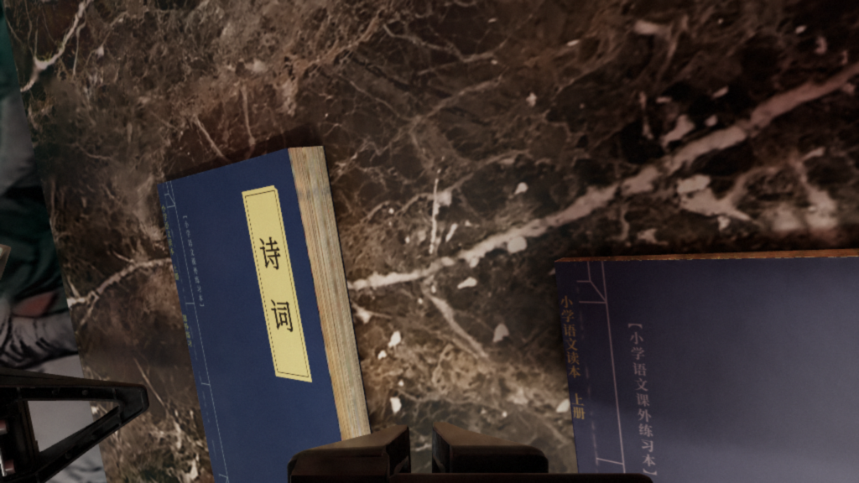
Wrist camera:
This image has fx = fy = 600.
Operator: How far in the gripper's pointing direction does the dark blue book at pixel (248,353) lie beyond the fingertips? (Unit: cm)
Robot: Counting only the direction the gripper points, the dark blue book at pixel (248,353) is ahead of the jaw tips by 10.8 cm.
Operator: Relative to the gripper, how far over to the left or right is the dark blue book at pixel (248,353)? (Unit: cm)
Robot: The lateral offset of the dark blue book at pixel (248,353) from the gripper fingertips is 9.1 cm to the left.
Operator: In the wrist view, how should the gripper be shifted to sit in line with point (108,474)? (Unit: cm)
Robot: The horizontal and vertical correction to target point (108,474) is 24.7 cm to the left and 14.9 cm down.
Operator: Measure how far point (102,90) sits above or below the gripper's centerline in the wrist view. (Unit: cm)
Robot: The gripper's vertical error to point (102,90), expressed in its own frame, is 13.6 cm up.
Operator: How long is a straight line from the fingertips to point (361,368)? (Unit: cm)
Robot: Measured at the fingertips, my distance to point (361,368) is 8.5 cm.
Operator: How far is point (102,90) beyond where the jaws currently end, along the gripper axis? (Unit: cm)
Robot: The forward distance from the fingertips along the gripper's pointing direction to point (102,90) is 19.8 cm.
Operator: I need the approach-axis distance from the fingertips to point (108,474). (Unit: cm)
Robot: To be level with point (108,474), the gripper must still advance 24.5 cm.
